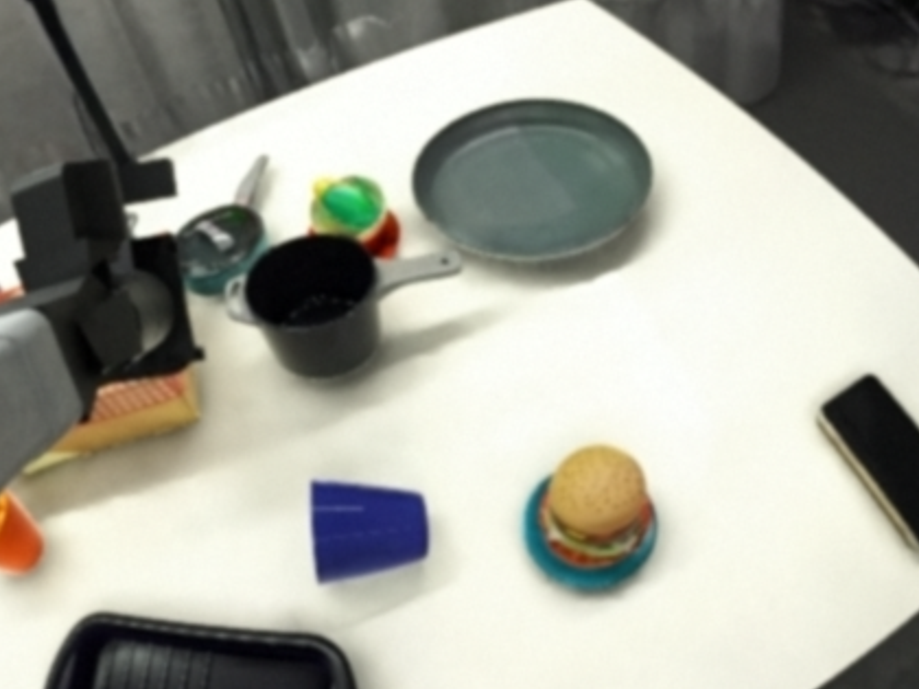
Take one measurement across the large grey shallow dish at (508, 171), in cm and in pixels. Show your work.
Actual span ≈ 25.0 cm
Edge pixels: (411, 181), (652, 181)
Span in pixels = 652 − 411 = 241 px
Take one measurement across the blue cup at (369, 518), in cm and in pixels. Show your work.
Actual span ≈ 6.4 cm
Edge pixels: (369, 483), (369, 575)
Span in pixels = 575 − 483 = 92 px
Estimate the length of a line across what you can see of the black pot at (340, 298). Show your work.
Actual span ≈ 11.3 cm
Edge pixels: (296, 236), (382, 326)
Span in pixels = √((382 − 296)² + (326 − 236)²) = 124 px
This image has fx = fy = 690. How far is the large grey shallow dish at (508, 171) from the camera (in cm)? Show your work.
Distance = focal length × actual span ÷ span in pixels = 690 × 25.0 ÷ 241 = 71.6 cm
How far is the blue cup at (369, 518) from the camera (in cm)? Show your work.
Distance = focal length × actual span ÷ span in pixels = 690 × 6.4 ÷ 92 = 48.0 cm
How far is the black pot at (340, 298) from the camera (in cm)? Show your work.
Distance = focal length × actual span ÷ span in pixels = 690 × 11.3 ÷ 124 = 62.9 cm
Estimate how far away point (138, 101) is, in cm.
132.1
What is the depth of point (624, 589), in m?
0.441
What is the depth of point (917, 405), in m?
0.459
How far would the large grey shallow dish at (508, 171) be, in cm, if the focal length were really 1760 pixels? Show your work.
Distance = focal length × actual span ÷ span in pixels = 1760 × 25.0 ÷ 241 = 182.6 cm
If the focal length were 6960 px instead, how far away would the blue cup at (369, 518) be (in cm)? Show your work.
Distance = focal length × actual span ÷ span in pixels = 6960 × 6.4 ÷ 92 = 484.2 cm
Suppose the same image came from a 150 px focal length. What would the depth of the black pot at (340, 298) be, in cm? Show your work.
Distance = focal length × actual span ÷ span in pixels = 150 × 11.3 ÷ 124 = 13.7 cm
